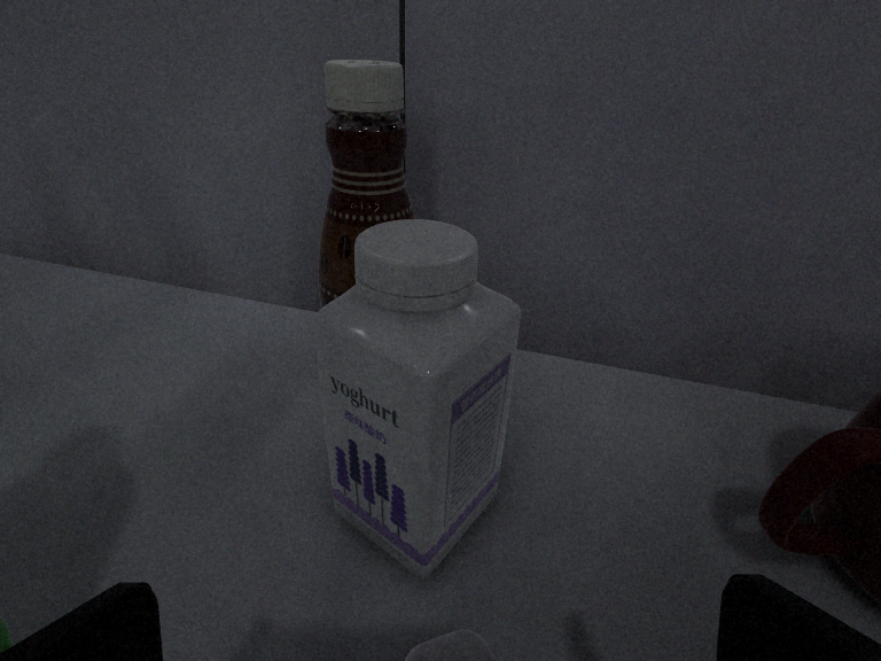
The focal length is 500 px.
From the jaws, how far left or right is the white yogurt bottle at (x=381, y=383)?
1.8 centimetres left.
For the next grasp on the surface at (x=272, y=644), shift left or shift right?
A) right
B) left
B)
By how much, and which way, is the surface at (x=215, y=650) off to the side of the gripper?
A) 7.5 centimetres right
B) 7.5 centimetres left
B)
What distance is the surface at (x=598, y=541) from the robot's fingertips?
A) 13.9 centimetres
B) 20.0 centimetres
A)
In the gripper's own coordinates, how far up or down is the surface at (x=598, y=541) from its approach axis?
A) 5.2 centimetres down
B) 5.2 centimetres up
A)
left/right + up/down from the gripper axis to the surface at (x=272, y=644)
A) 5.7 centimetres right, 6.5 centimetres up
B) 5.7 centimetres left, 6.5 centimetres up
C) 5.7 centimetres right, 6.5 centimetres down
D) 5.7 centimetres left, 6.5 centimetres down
D)
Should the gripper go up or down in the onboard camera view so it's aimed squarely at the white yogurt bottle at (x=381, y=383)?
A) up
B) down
A)
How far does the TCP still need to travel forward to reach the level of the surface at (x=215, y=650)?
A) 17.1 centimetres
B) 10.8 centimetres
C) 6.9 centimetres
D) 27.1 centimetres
C)
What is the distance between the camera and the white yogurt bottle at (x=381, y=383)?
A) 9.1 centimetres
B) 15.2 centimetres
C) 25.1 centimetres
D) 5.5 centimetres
B)
